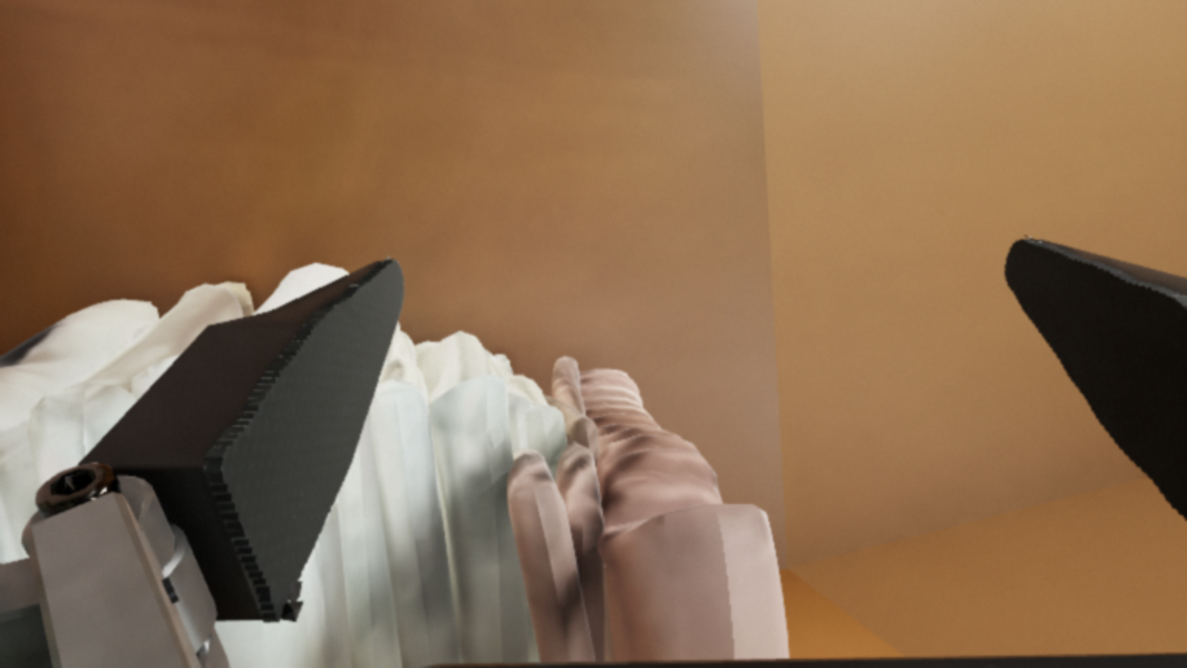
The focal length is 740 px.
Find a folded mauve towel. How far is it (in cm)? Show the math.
Pixel: (555, 518)
Endpoints: (517, 556), (597, 544)
Apparent size = √((597 − 517)² + (556 − 544)²) = 81 px
Real size ≈ 3.3 cm
Depth = focal length × real size / apparent size = 740 × 3.3 / 81 = 30.1 cm
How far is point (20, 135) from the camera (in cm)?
50.7
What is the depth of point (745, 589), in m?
0.266
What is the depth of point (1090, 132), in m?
0.801
